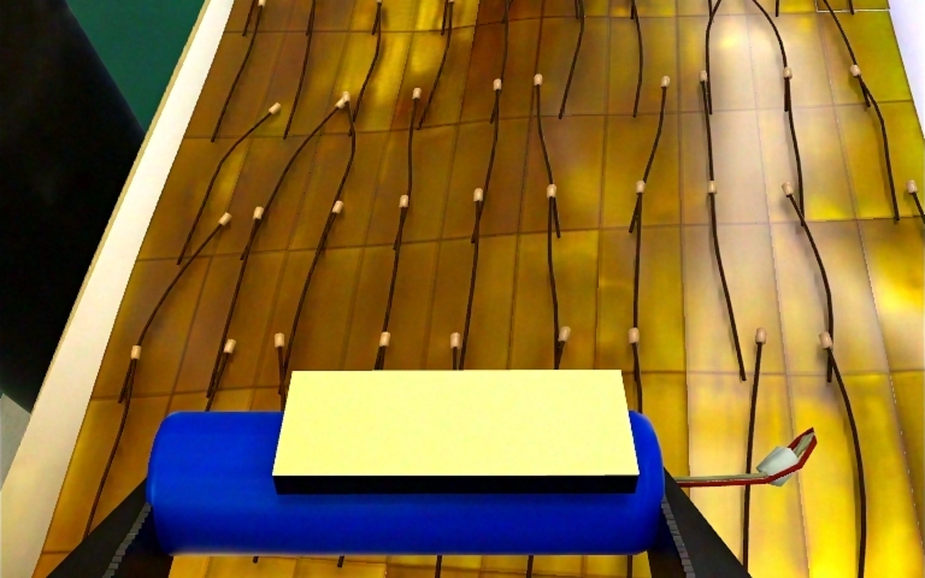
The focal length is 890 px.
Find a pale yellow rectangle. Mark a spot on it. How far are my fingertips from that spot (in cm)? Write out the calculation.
Where the fingertips would meet: at (413, 460), depth ≈ 12.9 cm
Pale yellow rectangle: at (424, 418), depth ≈ 11.4 cm
Forward = object depth - fingertip depth = 11.4 - 12.9 = -1.5 cm
Right of the fingertips ≈ 0.2 cm
Down from the fingertips ≈ -0.8 cm
Straight-line distance = √(forward² + right² + down²) = √((-1.5)² + 0.2² + (-0.8)²) = 1.7 cm
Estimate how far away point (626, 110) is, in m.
0.279
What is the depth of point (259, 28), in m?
0.321
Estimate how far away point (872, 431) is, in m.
0.202
